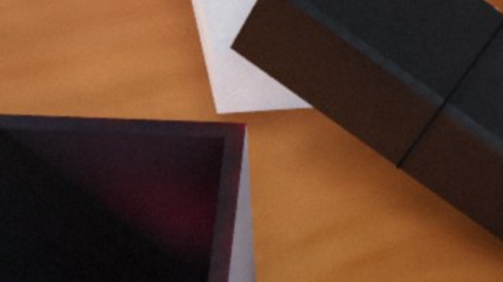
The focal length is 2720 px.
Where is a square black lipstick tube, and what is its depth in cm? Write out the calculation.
Pixel: (431, 81)
Opposite edges: (389, 161), (500, 11)
Span in pixels = sqrt((500 - 389)^2 + (161 - 11)^2) = 187 px
True span: about 3.2 cm
Distance = focal length * true span / span in pixels = 2720 * 3.2 / 187 = 46.5 cm
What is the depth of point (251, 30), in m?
0.46
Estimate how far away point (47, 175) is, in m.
0.43
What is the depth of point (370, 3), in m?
0.45
